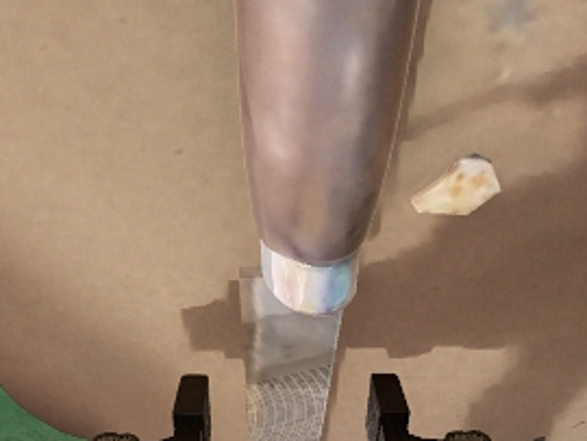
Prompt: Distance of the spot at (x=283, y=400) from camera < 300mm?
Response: yes

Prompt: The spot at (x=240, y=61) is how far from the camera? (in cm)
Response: 10.6cm

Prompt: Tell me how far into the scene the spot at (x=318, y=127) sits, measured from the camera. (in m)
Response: 0.103m

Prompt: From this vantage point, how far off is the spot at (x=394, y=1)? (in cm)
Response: 9.1cm

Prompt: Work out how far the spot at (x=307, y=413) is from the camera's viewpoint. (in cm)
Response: 19.1cm

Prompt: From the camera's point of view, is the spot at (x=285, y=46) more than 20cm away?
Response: no

